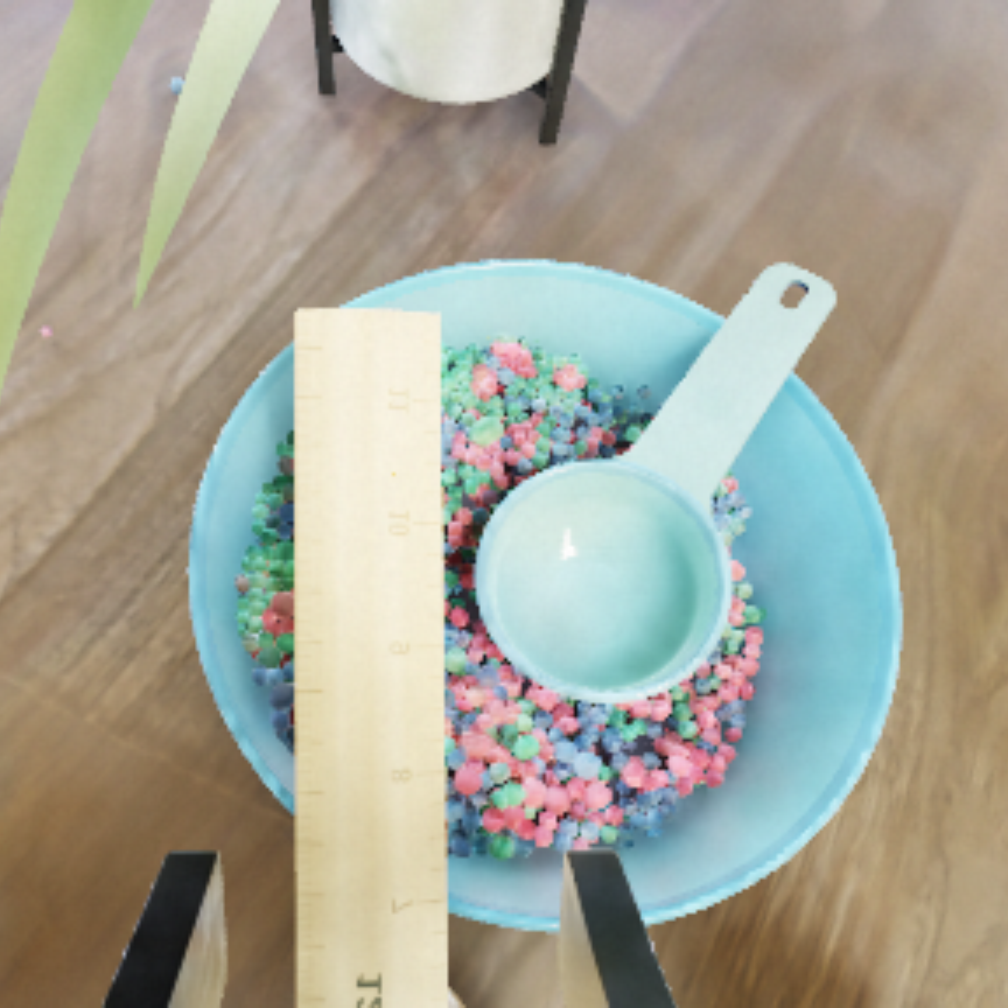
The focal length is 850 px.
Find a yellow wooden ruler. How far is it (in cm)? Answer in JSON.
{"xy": [379, 827], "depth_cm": 17.0}
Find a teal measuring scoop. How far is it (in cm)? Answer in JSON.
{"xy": [649, 607], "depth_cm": 23.2}
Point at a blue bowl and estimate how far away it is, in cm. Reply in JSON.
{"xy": [813, 547], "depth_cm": 23.1}
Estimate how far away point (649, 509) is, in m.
0.227
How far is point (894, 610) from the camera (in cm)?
20.5
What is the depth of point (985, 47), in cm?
38.6
